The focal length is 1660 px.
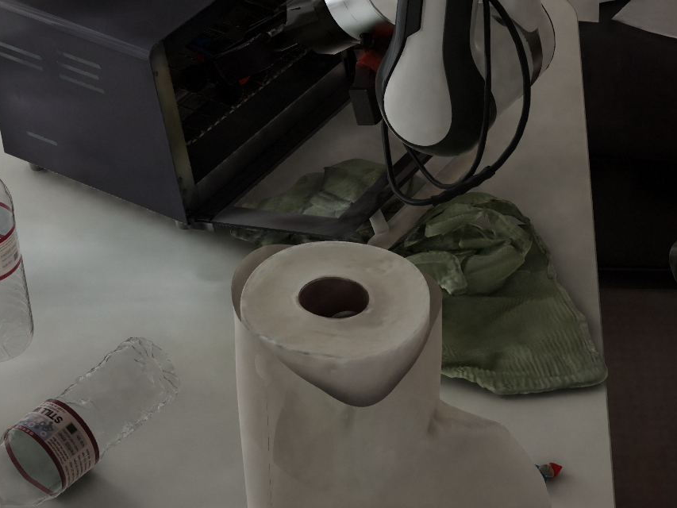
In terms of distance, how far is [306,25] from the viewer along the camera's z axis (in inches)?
56.81

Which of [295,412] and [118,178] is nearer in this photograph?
[295,412]

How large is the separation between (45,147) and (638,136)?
106.3 cm

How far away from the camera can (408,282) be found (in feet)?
3.40

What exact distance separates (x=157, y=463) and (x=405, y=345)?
384 mm

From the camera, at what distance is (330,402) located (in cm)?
99.3

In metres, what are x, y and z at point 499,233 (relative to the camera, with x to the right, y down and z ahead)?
(0.143, -0.018, 1.474)

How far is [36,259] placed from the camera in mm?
1518

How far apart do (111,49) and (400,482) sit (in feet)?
1.85

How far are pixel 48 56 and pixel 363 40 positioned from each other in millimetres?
290

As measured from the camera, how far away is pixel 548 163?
162.0 cm

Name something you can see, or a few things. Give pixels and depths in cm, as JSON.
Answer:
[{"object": "wire rack", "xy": [286, 66], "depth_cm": 160.7}]

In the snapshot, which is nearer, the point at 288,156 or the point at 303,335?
the point at 303,335

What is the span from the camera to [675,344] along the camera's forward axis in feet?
8.29

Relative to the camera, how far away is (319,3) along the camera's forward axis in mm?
1425

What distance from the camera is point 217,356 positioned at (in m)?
1.41

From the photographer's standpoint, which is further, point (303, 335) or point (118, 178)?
point (118, 178)

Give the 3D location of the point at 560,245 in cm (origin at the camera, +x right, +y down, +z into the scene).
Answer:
(20.3, -0.8, 151.8)
